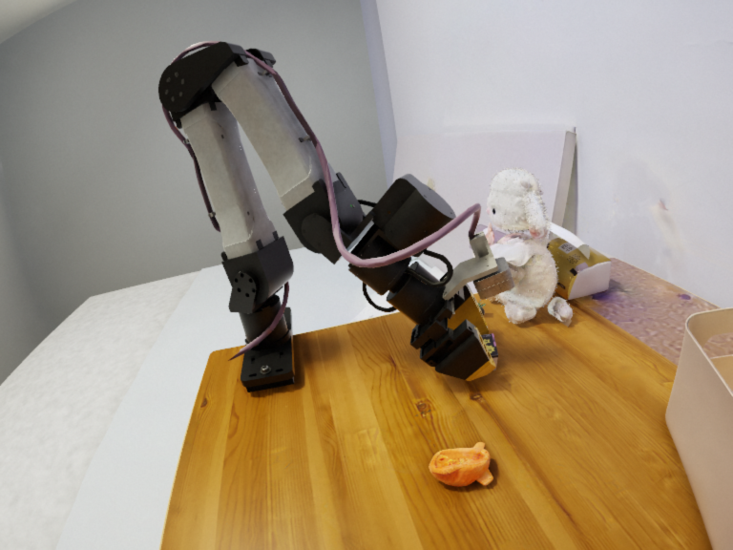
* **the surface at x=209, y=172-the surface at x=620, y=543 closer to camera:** The surface at x=620, y=543.
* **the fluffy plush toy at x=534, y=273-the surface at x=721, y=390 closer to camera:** The surface at x=721, y=390.
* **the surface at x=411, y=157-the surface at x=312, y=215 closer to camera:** The surface at x=312, y=215.
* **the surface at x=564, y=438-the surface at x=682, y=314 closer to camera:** The surface at x=564, y=438.
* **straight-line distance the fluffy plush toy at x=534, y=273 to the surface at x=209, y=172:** 44.3 cm.
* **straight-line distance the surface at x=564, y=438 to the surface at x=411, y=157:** 147.9 cm.
